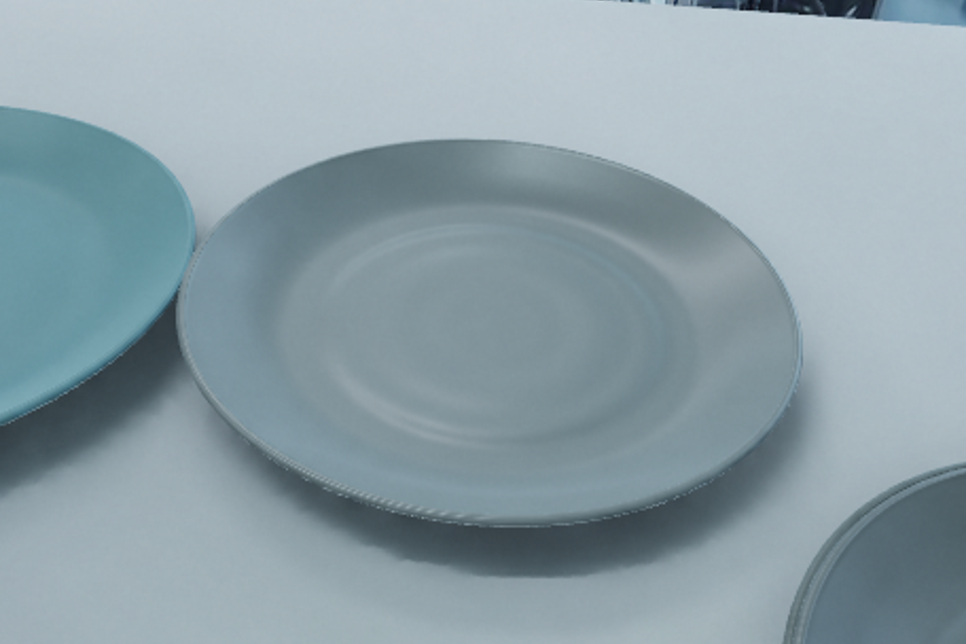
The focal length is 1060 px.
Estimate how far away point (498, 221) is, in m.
0.370
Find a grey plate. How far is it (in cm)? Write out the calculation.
Position in the image: (604, 325)
Edge pixels: (175, 310), (802, 354)
Size in pixels = sqrt((802 - 175)^2 + (354 - 310)^2) = 629 px
Physical size: about 17.9 cm
Depth = focal length * physical size / size in pixels = 1060 * 17.9 / 629 = 30.2 cm
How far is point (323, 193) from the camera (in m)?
0.360
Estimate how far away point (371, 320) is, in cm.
32.0
